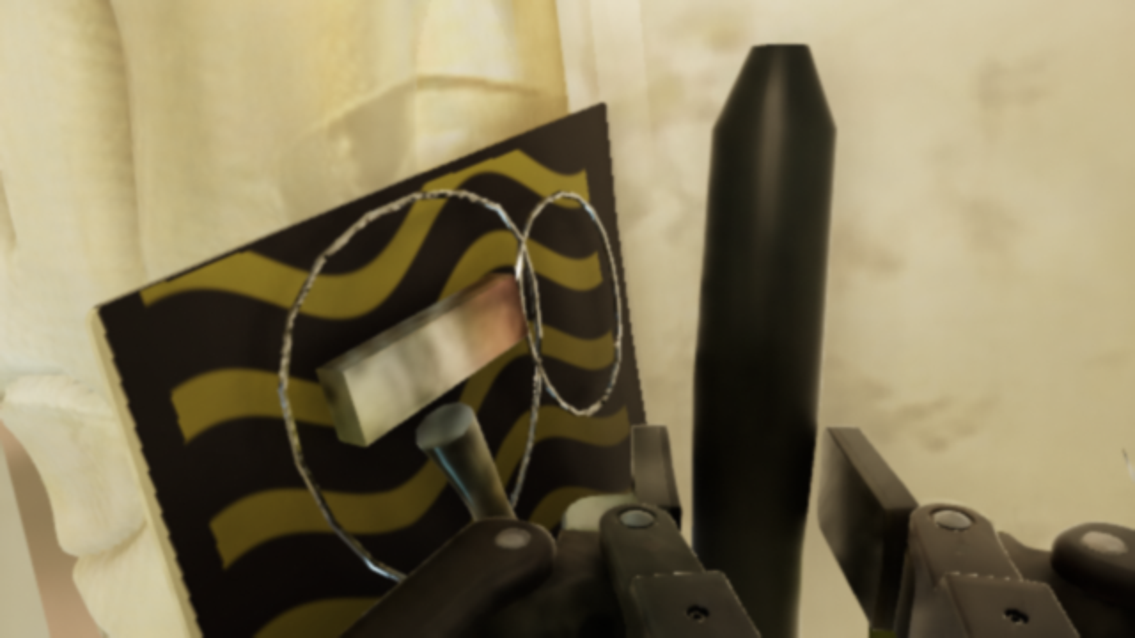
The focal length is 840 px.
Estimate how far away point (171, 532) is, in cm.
9.6
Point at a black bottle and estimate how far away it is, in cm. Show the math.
Location: (779, 360)
Endpoints: (697, 334), (824, 343)
Size in pixels = √((824 − 697)² + (343 − 334)²) = 127 px
Real size ≈ 2.3 cm
Distance = focal length × real size / size in pixels = 840 × 2.3 / 127 = 15.2 cm
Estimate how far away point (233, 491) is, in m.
0.104
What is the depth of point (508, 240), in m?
0.150
